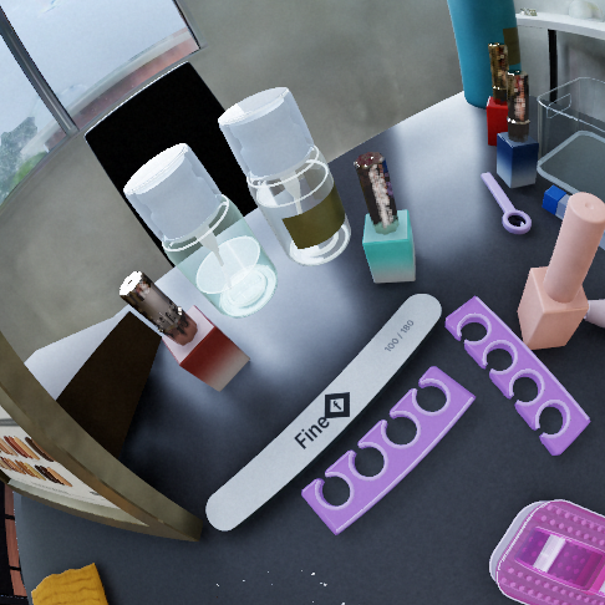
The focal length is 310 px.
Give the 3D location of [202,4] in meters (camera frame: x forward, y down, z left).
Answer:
(0.644, -0.964, 0.336)

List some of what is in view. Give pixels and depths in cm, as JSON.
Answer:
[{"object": "clear pump bottle", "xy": [273, 151], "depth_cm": 15.1}, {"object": "nail colour chart", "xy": [79, 430], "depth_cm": 9.6}, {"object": "purple toe separator", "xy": [442, 422], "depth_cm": 12.6}, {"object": "white nail file", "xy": [412, 319], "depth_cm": 16.3}, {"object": "pink nail brush", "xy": [535, 533], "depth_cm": 6.8}]

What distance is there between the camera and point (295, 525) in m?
0.127

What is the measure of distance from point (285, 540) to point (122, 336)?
0.552ft

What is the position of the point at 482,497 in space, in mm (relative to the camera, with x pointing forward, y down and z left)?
(105, 89, -79)

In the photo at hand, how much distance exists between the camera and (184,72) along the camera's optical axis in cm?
56.1

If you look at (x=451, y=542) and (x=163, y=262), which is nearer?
(x=451, y=542)

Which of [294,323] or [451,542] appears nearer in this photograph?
[451,542]

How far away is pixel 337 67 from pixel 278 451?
1.313 m

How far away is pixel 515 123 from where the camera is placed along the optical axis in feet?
0.512

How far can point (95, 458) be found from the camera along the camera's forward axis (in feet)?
0.321

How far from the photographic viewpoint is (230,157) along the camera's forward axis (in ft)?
2.246

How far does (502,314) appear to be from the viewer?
0.150 m

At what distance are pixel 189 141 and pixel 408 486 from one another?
0.762 m

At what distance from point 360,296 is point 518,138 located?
16.7 cm

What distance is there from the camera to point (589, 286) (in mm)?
131

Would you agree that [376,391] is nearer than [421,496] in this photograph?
No

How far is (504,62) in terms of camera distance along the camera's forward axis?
0.163 meters
